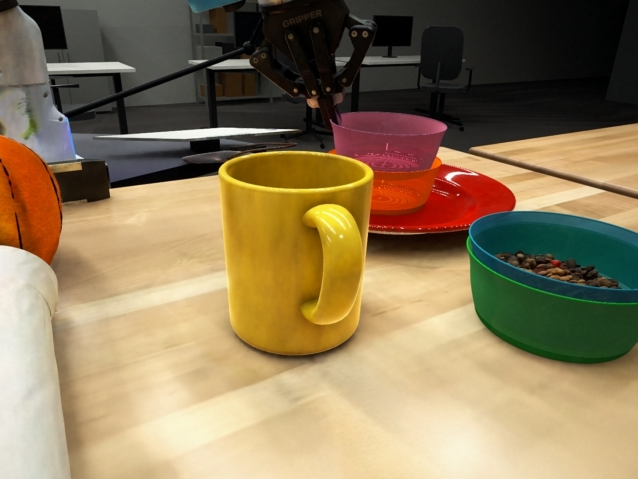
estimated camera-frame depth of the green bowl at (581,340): 26.7 cm
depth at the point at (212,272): 37.7 cm
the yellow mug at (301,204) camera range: 24.1 cm
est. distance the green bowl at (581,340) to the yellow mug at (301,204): 17.0 cm
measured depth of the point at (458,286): 36.7 cm
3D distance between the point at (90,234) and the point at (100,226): 1.8 cm
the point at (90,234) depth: 43.8 cm
